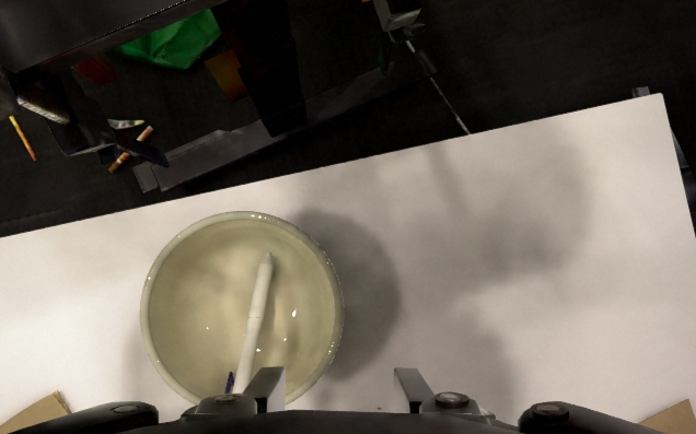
What's the straight distance from the point at x=315, y=271 over to the white pen at x=247, y=354 (cm)?
Answer:
7.3 cm
Give me the range from the camera to the white pen at x=247, y=354. Use cm.
Answer:
33.1 cm
Which is closer to where the photo was taken from, the point at x=162, y=340 or the point at x=572, y=118?
Answer:
the point at x=162, y=340
Tell me: the point at x=630, y=54 or the point at x=315, y=271, which is nearer the camera?
Answer:
the point at x=315, y=271
What's the camera's distance to the point at x=339, y=151 (cm)?
Answer:
111.3 cm
